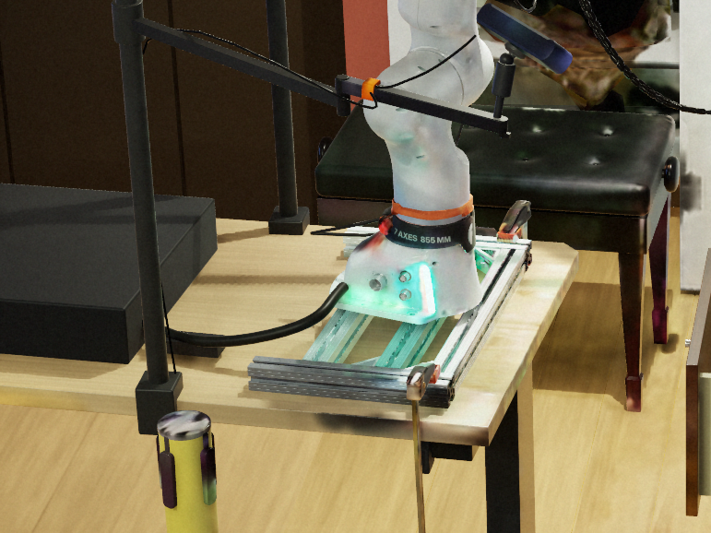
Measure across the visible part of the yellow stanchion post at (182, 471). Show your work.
Real size ≈ 6.9 cm
Endpoints: (158, 473), (215, 470)
Size in the image = √((215 − 158)² + (473 − 470)²) = 57 px
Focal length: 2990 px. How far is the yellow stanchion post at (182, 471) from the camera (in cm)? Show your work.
Depth = focal length × real size ÷ size in the image = 2990 × 6.9 ÷ 57 = 361.9 cm
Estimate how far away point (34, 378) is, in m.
4.312
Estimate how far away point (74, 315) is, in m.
4.333
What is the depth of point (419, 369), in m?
4.140
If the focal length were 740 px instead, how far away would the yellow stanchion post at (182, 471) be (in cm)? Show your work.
Depth = focal length × real size ÷ size in the image = 740 × 6.9 ÷ 57 = 89.6 cm
